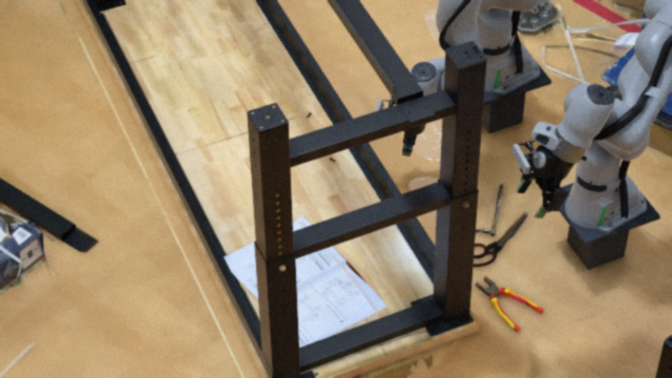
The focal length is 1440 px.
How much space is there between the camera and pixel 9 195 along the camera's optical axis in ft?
13.99

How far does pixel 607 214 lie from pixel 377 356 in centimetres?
72.9

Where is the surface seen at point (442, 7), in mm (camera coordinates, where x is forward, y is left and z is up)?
(3782, -280, 476)

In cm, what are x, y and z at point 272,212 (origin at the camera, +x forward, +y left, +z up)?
(330.2, 14.6, -5.4)

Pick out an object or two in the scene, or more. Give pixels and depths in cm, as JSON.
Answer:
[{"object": "black metal rail", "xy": [8, 195], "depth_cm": 426.5}, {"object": "silver socket wrench", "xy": [497, 211], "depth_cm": 420.4}, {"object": "long black metal bar", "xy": [359, 16], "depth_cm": 351.7}]

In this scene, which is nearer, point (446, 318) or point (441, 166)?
point (441, 166)

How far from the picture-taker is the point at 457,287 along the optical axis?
149.59 inches

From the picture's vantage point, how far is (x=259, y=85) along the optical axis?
4559 millimetres

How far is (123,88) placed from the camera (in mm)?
4560

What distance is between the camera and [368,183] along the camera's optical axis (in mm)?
4258

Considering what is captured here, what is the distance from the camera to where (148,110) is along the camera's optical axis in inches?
173.31

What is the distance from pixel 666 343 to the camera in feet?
8.85

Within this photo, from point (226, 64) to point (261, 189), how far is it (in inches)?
57.50

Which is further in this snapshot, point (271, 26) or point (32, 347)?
point (271, 26)

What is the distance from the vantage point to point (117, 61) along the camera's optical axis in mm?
4561

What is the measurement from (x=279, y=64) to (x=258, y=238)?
131.5cm

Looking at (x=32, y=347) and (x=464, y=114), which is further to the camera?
(x=32, y=347)

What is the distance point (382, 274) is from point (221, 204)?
1.776 ft
